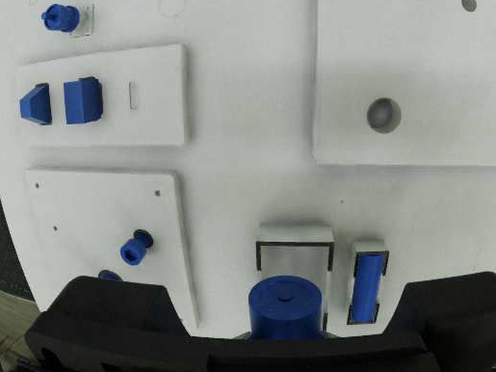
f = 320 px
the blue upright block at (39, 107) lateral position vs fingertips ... Left: 13.5 cm
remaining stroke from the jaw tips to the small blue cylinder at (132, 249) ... 2.2 cm
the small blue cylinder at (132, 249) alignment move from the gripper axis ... Left: 7.8 cm and up: 3.7 cm
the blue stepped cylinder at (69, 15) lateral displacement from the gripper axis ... Left: 10.8 cm
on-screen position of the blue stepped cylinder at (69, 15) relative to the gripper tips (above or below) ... Above
